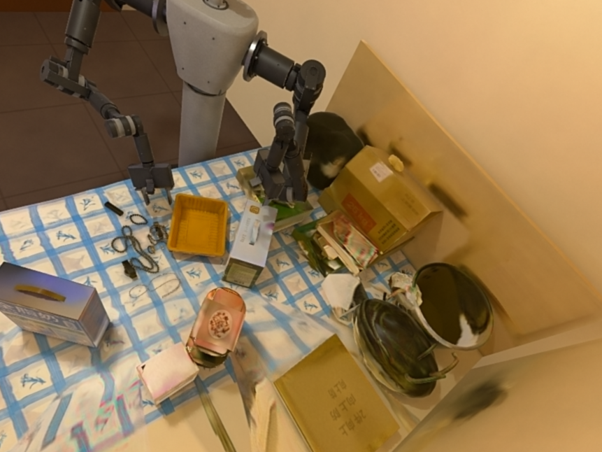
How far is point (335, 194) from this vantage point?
5.249 feet

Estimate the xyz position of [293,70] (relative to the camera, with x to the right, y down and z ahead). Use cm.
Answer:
(-2.9, -55.6, 127.0)

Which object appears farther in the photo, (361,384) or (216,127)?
(216,127)

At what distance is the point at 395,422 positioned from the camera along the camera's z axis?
1147 millimetres

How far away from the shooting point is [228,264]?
46.99 inches

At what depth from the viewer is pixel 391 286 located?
1362 mm

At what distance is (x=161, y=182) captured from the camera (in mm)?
1198

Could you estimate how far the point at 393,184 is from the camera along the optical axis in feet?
4.61

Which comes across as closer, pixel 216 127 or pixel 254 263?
pixel 254 263

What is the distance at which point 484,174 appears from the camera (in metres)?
1.34

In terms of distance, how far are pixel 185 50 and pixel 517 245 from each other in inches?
56.42

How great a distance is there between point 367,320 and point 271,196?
612 mm

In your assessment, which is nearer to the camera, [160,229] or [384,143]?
[160,229]

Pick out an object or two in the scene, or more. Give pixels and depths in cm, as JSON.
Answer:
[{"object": "instant meal tub", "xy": [208, 334], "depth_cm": 92.7}, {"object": "orange plastic tray", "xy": [189, 228], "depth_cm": 138.1}, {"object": "blue milk carton box", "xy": [67, 299], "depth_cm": 81.6}, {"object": "brown carton", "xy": [403, 211], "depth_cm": 136.8}, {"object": "flat yellow box", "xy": [320, 412], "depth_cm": 107.9}]

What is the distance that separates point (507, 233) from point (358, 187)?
0.60 m

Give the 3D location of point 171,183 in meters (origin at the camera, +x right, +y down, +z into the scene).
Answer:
(-0.470, -0.149, 1.211)

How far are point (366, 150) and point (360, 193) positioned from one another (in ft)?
0.61

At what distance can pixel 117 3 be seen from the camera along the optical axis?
1.34 meters
